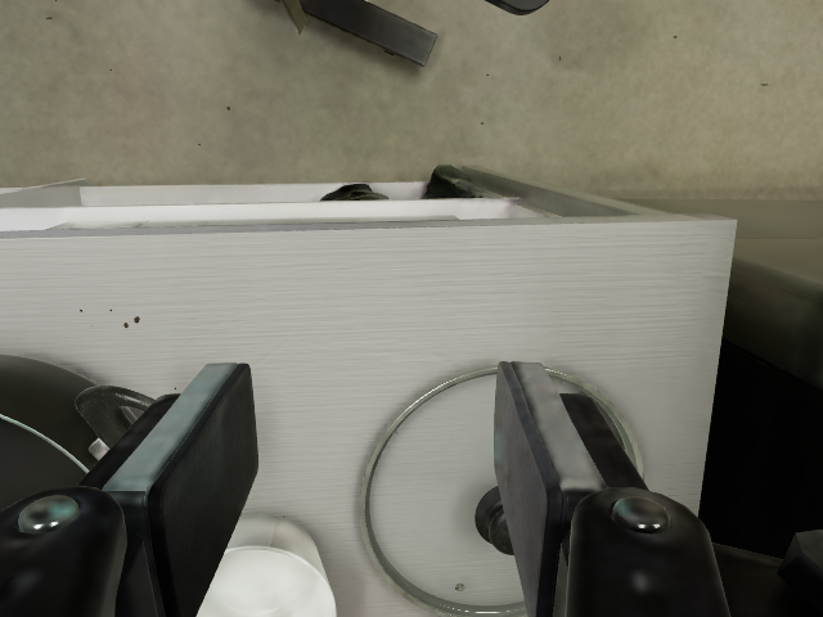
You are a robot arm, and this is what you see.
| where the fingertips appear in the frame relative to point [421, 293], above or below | below |
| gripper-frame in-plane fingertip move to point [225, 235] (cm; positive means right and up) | -13.1, -4.4 |
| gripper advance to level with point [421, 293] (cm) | 37.3 |
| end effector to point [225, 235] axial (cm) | 35.9 |
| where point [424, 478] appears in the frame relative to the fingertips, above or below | below |
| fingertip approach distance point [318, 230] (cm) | 36.7 |
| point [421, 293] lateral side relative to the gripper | right |
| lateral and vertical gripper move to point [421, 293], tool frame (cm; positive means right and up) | 1.4, -9.3 |
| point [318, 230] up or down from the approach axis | down |
